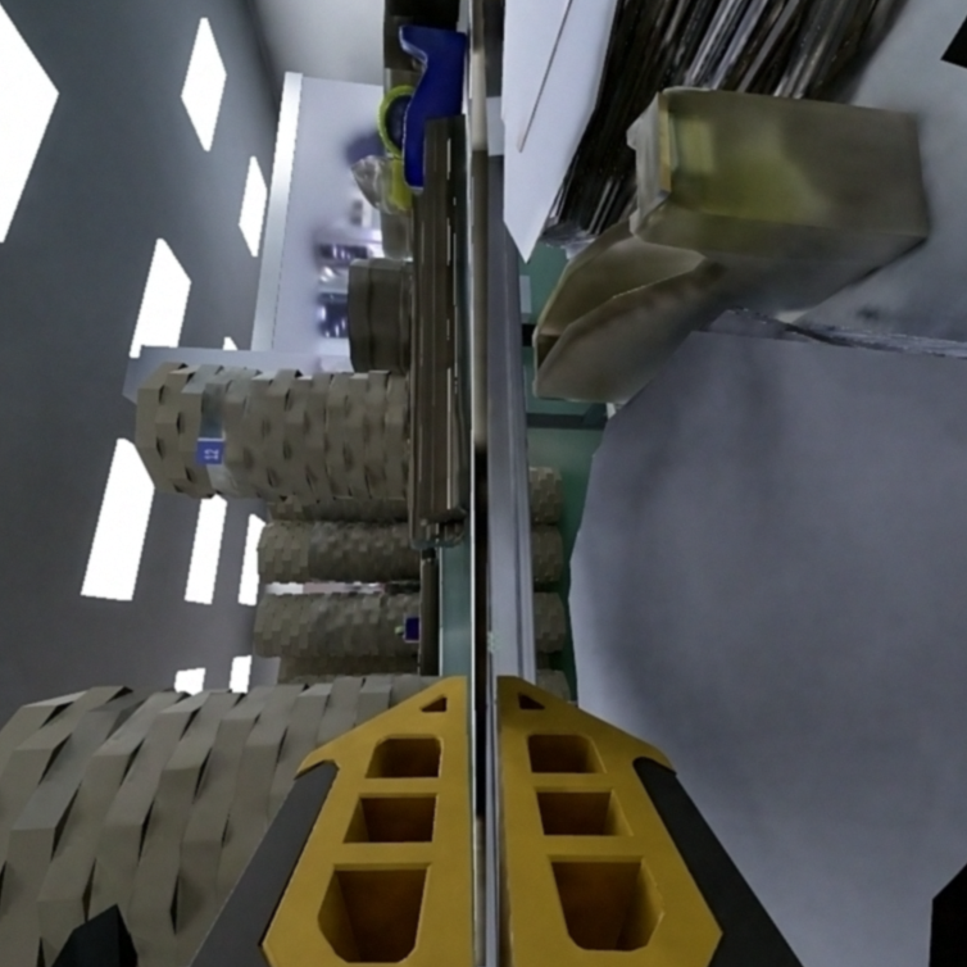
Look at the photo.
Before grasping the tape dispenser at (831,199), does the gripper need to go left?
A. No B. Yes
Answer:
A.
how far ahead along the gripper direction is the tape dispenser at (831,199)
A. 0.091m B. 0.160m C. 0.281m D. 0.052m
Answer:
B.
